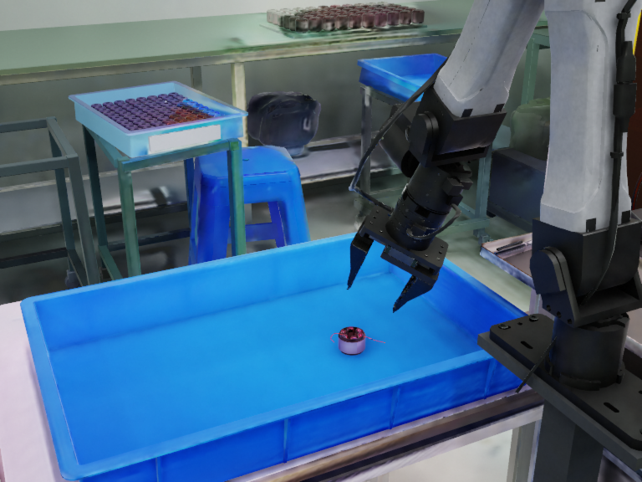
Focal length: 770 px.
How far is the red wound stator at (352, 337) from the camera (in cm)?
99.4
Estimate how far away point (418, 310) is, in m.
1.094
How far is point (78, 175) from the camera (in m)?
2.073
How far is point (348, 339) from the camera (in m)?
0.979
